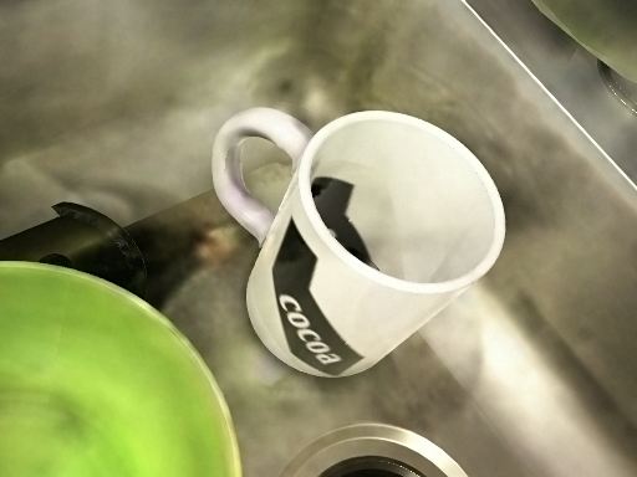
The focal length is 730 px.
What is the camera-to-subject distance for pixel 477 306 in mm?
393

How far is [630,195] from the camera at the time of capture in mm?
306

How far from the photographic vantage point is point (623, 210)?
31.1 centimetres

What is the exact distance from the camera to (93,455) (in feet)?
0.979

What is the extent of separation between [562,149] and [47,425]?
0.247 m

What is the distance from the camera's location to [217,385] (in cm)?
24.7

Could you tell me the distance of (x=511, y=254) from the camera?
0.370m

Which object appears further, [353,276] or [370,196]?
[370,196]

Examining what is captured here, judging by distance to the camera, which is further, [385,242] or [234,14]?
[385,242]

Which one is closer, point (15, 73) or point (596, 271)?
point (15, 73)

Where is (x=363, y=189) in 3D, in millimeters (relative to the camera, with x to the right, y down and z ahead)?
(22, -24, 356)

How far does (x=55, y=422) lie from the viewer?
0.983 ft

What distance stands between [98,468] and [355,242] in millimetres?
169

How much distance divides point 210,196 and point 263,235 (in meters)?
0.047

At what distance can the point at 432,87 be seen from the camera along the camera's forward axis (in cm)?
36.5

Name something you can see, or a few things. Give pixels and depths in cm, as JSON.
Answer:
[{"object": "white mug", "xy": [330, 311], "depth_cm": 29.9}]

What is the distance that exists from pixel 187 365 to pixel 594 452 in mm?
228

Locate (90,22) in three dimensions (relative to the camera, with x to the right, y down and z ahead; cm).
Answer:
(-8.8, -8.3, 28.4)
